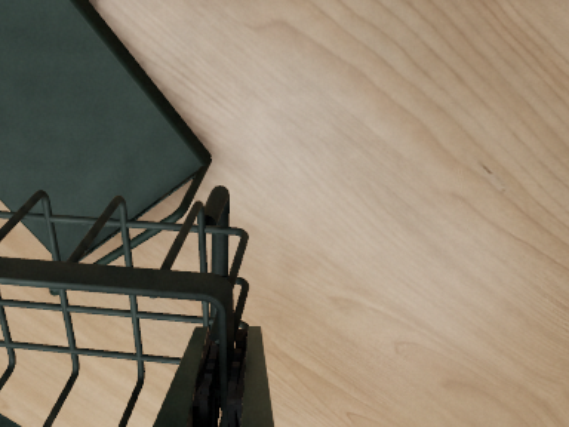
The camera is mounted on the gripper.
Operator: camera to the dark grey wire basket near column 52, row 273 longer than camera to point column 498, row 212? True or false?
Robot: false
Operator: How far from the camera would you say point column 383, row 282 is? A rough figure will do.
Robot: 38 centimetres
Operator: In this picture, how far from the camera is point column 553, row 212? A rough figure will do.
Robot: 35 centimetres
